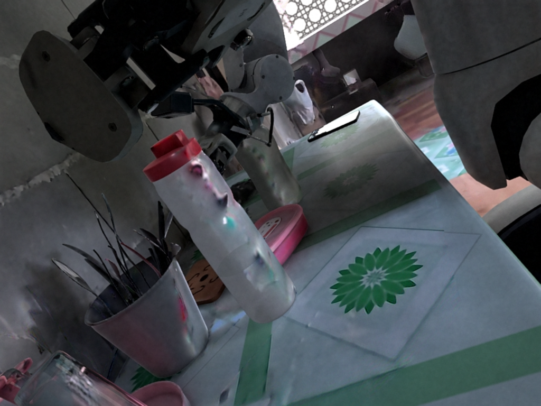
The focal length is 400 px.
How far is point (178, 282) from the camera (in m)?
0.539
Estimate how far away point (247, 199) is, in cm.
105.0
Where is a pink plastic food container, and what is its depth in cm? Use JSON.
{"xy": [301, 228], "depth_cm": 69.7}
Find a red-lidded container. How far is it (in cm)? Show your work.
Position in the image: (232, 248)
Endpoints: (178, 168), (278, 318)
Span in pixels = √((278 − 178)² + (318 − 168)²) = 180 px
Physical span ≈ 23.4 cm
Depth = focal length × physical span / span in pixels = 400 × 23.4 / 180 = 52.0 cm
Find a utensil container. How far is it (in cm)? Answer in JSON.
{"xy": [161, 339], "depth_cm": 52.0}
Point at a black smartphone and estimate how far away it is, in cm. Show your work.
Position in the image: (326, 131)
Endpoints: (308, 138), (359, 115)
Span in pixels = √((359 − 308)² + (138 − 115)²) = 56 px
Physical span ≈ 16.7 cm
Depth = focal length × physical span / span in pixels = 400 × 16.7 / 56 = 119.3 cm
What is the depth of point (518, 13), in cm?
48.6
